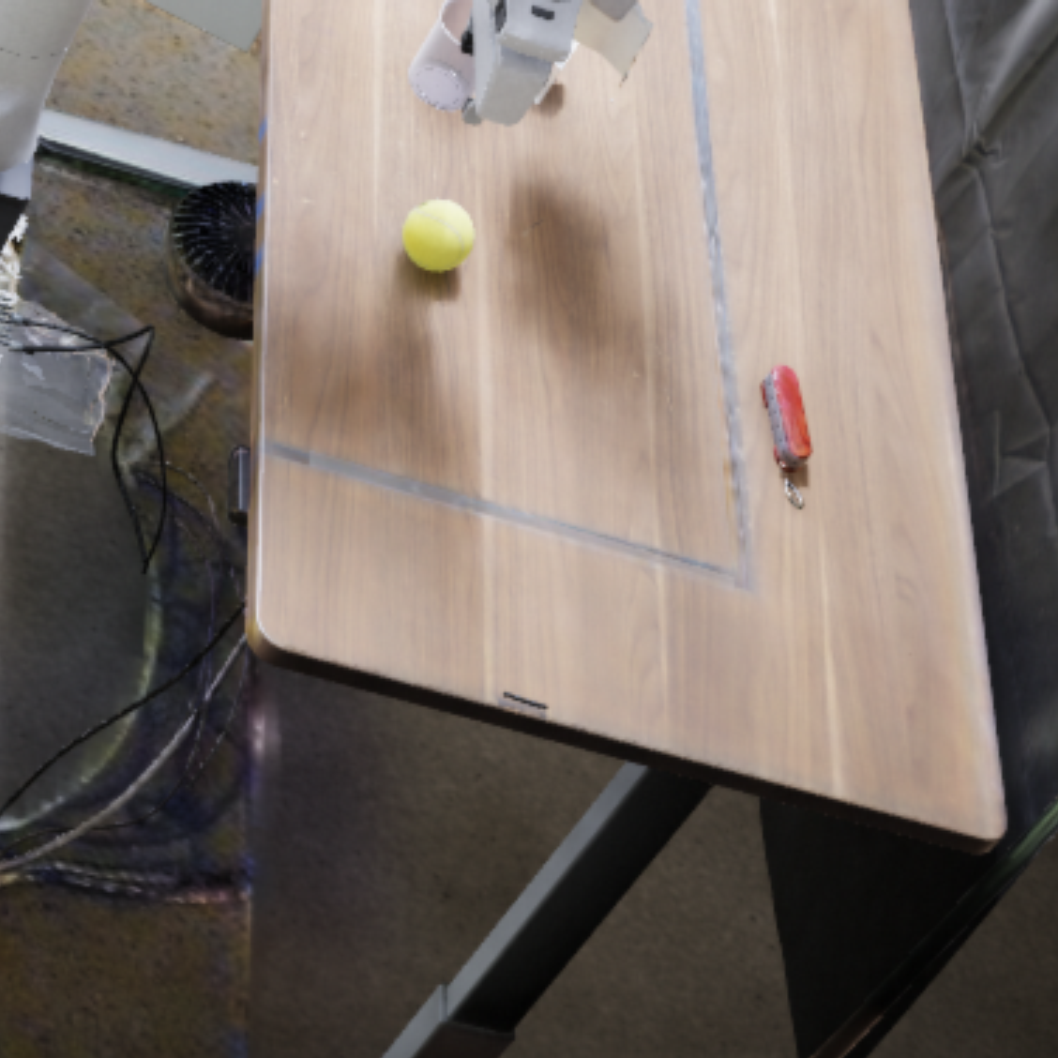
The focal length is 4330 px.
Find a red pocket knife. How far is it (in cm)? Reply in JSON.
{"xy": [789, 429], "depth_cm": 409.8}
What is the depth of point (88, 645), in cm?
474.2
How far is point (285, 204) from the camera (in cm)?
400.5
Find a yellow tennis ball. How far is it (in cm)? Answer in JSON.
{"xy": [431, 232], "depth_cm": 399.2}
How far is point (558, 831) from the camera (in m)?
4.897
